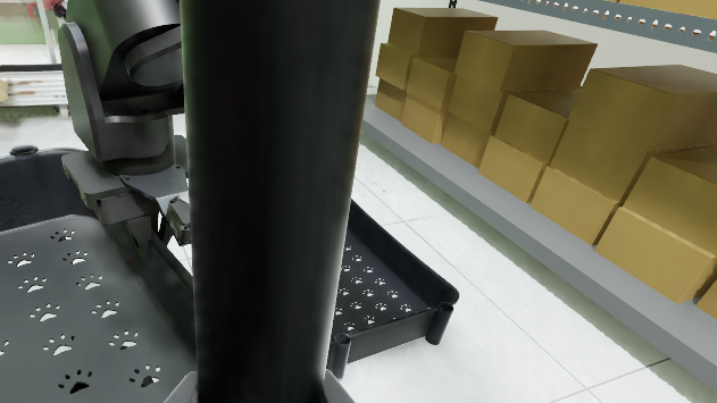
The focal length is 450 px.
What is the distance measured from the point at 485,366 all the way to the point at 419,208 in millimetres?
602

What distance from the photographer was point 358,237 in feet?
3.88

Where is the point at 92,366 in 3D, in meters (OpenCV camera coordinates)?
(-0.221, 0.136, 0.327)

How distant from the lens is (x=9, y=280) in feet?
1.29

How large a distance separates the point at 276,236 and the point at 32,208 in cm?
54.1

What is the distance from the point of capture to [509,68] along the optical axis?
1310 mm

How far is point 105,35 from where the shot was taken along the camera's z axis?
0.24 meters

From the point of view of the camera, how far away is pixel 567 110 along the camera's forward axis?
1243mm

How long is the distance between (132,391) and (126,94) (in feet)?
0.73

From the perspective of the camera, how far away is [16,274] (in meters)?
0.40

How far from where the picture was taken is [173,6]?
9.56 inches

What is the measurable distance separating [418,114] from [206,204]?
1601 millimetres

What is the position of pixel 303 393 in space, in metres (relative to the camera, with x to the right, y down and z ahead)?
(-0.011, 0.038, 0.084)

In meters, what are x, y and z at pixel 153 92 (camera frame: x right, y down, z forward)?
(-0.147, -0.074, 0.312)

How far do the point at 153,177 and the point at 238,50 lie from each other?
29.9cm

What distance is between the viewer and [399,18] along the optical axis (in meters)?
1.71

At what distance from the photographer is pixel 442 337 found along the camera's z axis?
3.010 ft
